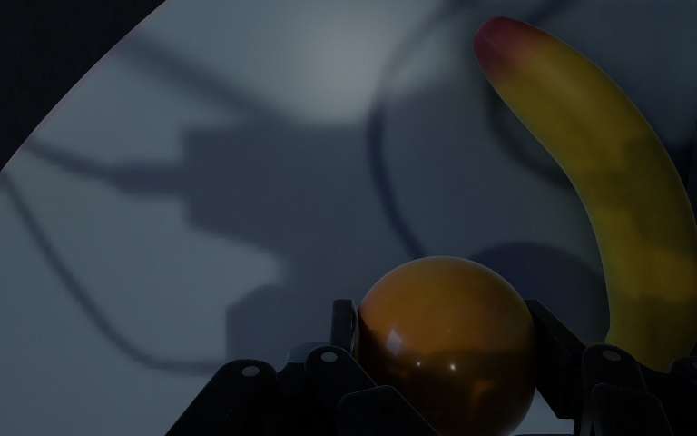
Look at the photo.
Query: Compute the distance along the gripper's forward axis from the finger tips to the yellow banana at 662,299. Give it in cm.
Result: 2.3
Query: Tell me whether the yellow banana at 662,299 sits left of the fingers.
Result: No
